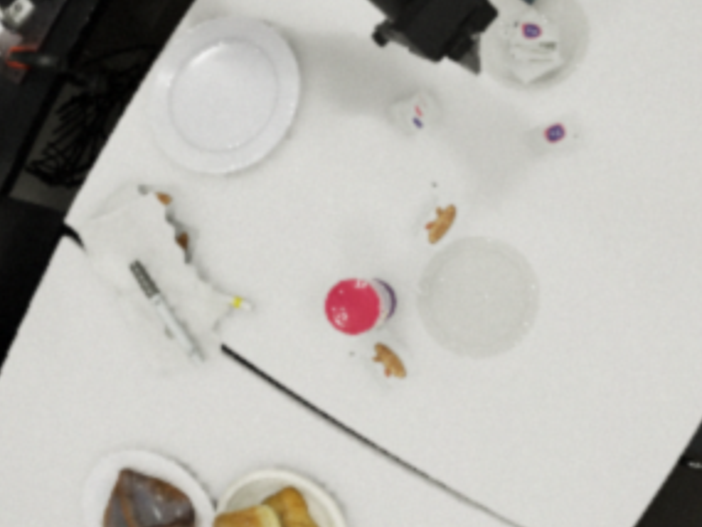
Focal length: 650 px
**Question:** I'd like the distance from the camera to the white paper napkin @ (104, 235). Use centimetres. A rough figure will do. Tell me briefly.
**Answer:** Close to 72 centimeters.

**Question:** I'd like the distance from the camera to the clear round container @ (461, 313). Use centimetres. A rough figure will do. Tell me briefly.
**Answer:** Close to 63 centimeters.

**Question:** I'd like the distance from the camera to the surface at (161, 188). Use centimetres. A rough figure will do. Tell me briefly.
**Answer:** Close to 73 centimeters.

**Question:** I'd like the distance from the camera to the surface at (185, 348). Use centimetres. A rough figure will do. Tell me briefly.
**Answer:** Close to 70 centimeters.

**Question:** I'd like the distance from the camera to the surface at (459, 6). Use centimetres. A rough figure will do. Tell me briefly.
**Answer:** Close to 37 centimeters.

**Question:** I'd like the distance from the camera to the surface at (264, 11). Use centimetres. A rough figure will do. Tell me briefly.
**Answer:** Close to 71 centimeters.

